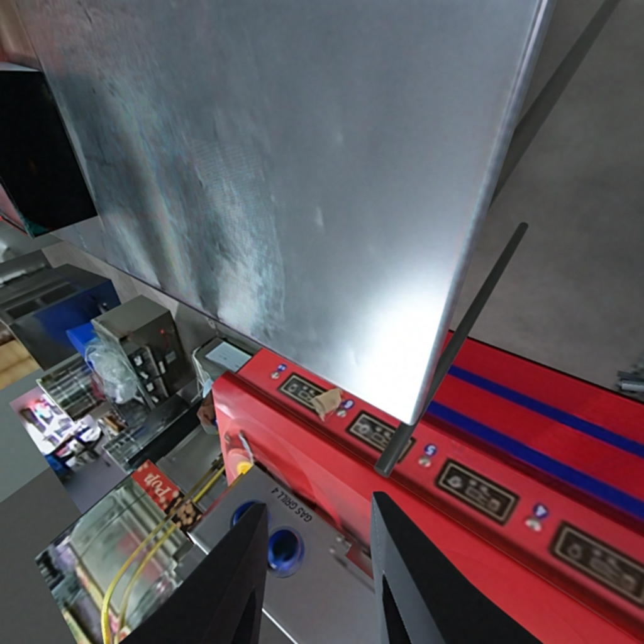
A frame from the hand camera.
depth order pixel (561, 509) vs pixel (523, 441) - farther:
Pixel (523, 441)
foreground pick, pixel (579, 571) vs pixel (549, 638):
Pixel (549, 638)
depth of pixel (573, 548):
55.2 cm
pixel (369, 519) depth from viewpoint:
60.5 cm
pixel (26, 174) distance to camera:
41.1 cm
